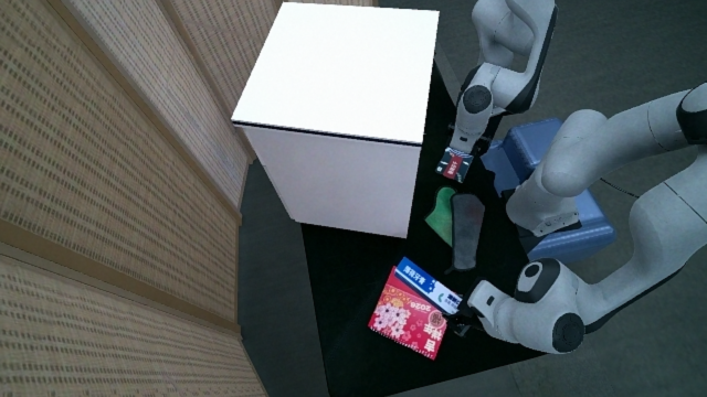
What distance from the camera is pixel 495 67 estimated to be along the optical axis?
0.94 m

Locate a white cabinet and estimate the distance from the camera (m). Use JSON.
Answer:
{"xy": [325, 87], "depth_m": 0.778}

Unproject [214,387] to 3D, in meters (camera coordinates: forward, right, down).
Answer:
(1.164, -0.447, 0.611)

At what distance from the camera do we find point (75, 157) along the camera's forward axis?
2.959 ft

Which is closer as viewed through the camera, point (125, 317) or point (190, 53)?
point (125, 317)

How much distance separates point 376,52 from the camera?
2.687 ft

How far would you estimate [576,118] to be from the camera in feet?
2.98

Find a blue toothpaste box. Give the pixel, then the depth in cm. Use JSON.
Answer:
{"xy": [420, 281], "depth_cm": 95.1}

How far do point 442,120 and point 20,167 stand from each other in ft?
4.14

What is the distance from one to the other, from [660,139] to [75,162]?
4.279 ft

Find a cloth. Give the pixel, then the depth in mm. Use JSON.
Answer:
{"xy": [462, 221], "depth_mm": 1194}

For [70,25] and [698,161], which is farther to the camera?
[70,25]

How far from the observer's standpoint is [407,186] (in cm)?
86.7

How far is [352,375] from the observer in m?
1.02

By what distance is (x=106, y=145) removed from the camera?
1026 millimetres

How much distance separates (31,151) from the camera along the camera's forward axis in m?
0.78

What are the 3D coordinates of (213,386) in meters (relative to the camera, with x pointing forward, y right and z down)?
(1.162, -0.449, 0.606)

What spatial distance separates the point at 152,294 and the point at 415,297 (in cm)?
81.9

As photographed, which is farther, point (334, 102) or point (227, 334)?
point (227, 334)

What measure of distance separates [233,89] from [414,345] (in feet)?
4.93
